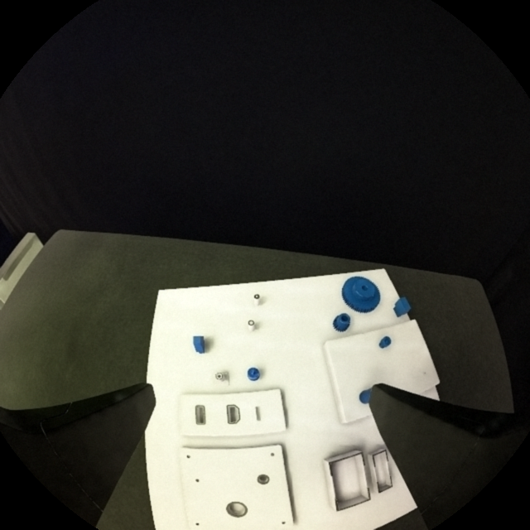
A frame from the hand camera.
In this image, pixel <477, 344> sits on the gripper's right.
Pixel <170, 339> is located 232 mm from the end effector's fingertips.
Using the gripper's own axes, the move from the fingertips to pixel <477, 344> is 384 mm to the right, 91 mm down and 164 mm forward.
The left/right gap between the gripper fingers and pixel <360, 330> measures 133 mm to the right.
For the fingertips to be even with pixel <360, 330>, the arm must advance 200 mm.
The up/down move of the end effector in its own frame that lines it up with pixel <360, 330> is 39 mm down.
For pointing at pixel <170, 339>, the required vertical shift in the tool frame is down.
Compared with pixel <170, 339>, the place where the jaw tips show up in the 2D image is lower.
